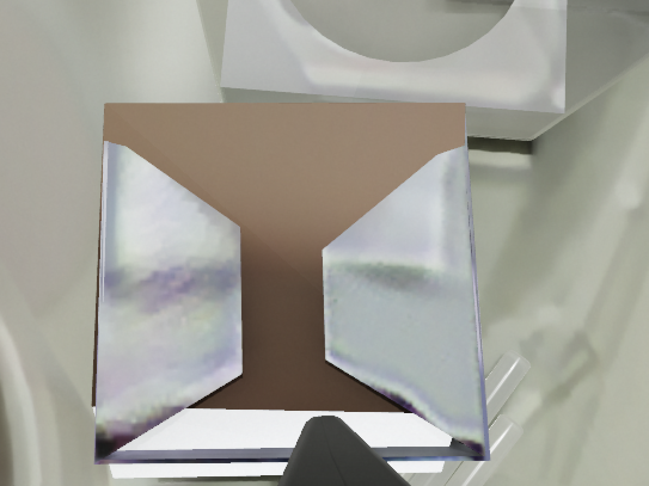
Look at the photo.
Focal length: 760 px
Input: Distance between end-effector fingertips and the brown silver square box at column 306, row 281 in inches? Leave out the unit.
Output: 2.0
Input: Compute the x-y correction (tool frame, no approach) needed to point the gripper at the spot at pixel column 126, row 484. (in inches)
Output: 1.8 left, then 3.0 down
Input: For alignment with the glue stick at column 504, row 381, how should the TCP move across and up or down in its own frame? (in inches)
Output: 2.2 right, then 1.8 down
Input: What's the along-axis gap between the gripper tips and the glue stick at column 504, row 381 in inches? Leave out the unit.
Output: 3.6
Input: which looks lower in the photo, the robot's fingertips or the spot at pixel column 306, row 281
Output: the robot's fingertips
